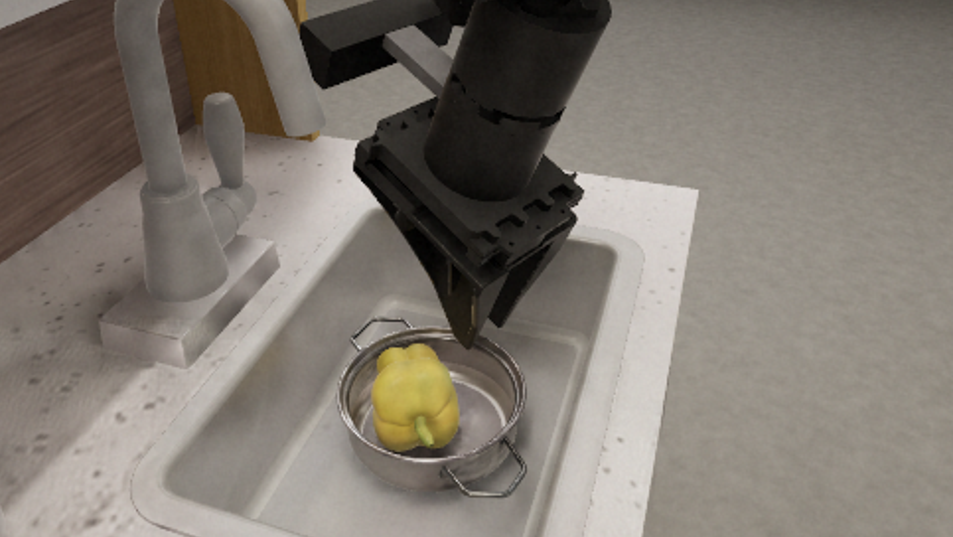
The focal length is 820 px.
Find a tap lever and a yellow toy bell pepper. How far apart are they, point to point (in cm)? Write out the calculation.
Tap lever: pixel (227, 143), depth: about 44.4 cm
Yellow toy bell pepper: pixel (417, 397), depth: about 41.5 cm
Offset across the image: about 16.6 cm
Depth offset = 44.4 - 41.5 = 2.9 cm
Total distance = sqrt(offset across the image^2 + depth offset^2) = sqrt(16.6^2 + 2.9^2) = 16.9 cm
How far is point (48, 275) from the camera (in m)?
0.475
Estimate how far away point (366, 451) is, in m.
0.415
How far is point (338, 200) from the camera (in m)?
0.540
